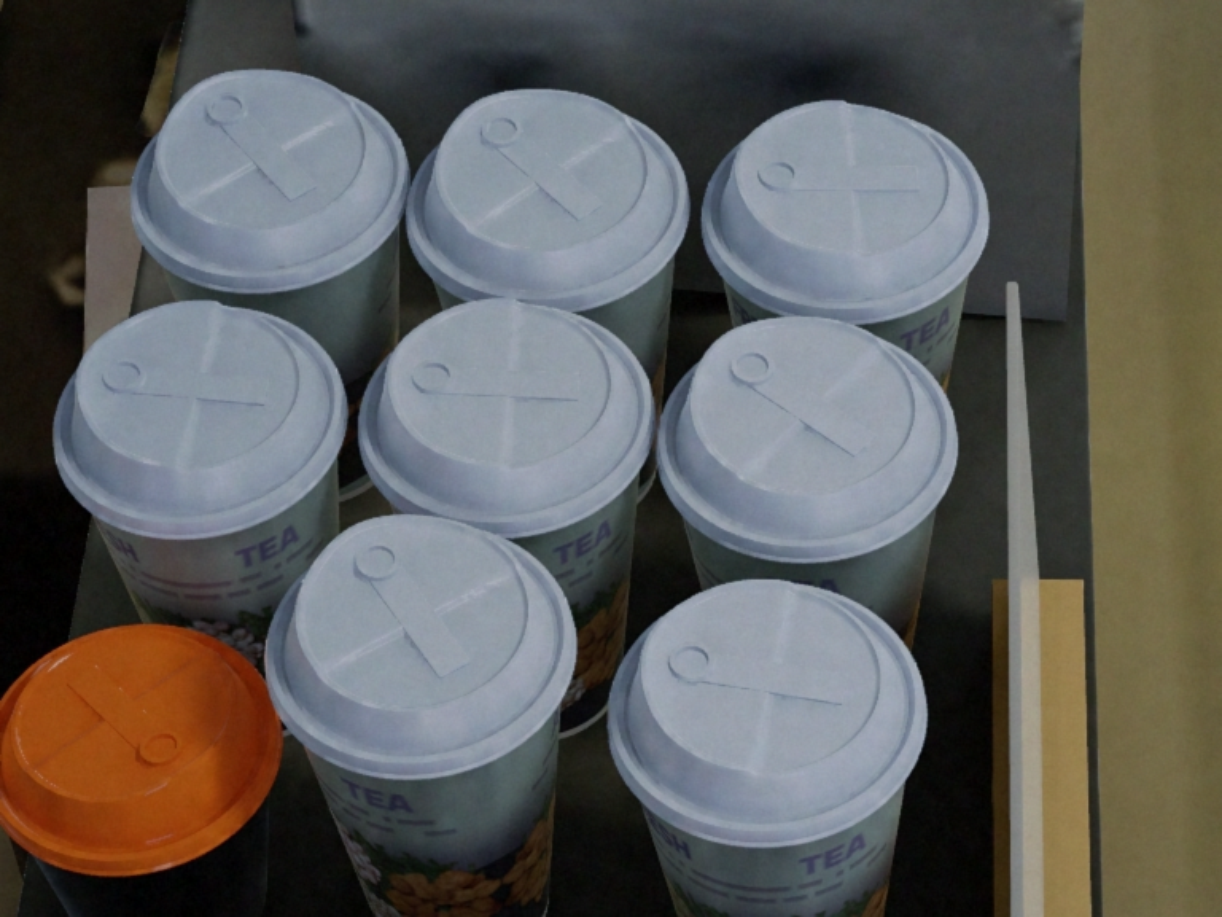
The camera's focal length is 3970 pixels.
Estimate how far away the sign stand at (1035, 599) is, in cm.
129.5
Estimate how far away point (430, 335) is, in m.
1.245
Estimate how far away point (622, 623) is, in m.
1.305
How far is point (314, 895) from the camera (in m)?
1.290
